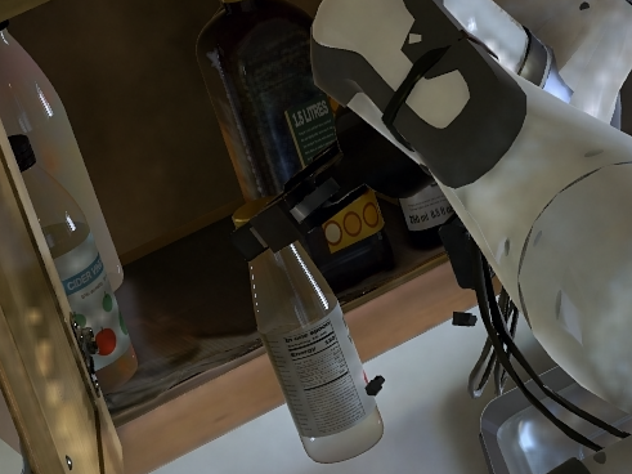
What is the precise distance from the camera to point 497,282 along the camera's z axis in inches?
85.41

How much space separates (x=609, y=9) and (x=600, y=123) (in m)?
0.209

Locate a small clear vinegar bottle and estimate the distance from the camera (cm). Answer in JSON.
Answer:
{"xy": [296, 330], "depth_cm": 194.7}

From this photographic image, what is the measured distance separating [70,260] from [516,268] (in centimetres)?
67.3

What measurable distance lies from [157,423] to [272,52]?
265 mm

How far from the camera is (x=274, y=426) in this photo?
97.48 inches

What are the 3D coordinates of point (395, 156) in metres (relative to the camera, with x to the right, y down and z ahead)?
(0.048, -0.048, 1.822)

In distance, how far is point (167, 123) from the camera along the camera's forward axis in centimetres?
234.5

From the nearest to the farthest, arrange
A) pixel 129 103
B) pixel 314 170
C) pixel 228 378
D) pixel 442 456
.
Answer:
pixel 314 170, pixel 228 378, pixel 129 103, pixel 442 456

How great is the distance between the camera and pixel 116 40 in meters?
2.310

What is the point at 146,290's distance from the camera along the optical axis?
2.268 m

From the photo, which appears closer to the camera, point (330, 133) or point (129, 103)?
point (330, 133)

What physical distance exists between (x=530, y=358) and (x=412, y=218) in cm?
42.4

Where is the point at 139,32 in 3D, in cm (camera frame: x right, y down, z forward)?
(-13.4, -15.5, 231.7)

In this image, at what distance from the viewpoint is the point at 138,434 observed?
81.55 inches

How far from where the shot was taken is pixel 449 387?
254.0 centimetres

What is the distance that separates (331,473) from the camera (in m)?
2.509

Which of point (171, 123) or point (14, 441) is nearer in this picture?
point (14, 441)
